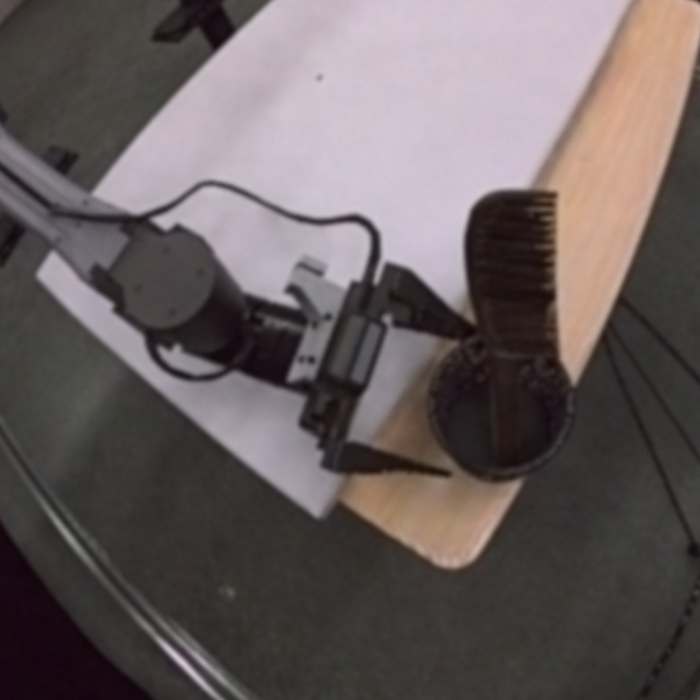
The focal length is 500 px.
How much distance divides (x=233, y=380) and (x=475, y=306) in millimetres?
234

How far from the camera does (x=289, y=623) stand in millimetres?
933

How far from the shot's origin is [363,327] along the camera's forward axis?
24.6 centimetres

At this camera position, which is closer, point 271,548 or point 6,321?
point 271,548

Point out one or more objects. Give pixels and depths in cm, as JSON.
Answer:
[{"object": "dark brown comb", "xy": [498, 216], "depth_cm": 24.3}]

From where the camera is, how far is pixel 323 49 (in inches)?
21.81

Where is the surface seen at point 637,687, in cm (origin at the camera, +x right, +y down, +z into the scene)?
(56.6, 65.7, 70.4)

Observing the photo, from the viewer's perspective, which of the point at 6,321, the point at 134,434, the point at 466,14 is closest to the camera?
the point at 466,14

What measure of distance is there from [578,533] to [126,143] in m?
1.86

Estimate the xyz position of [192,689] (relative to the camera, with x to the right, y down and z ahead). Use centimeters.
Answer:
(-36.2, 78.4, 92.5)

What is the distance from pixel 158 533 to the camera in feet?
3.53

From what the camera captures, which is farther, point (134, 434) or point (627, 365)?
point (134, 434)

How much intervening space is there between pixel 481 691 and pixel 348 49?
1096mm

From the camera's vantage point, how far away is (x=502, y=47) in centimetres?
48.2

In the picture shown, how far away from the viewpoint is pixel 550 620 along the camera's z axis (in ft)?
2.64

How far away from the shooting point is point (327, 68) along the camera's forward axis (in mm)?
538

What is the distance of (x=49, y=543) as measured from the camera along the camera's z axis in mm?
1151

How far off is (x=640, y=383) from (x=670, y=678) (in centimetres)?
61.6
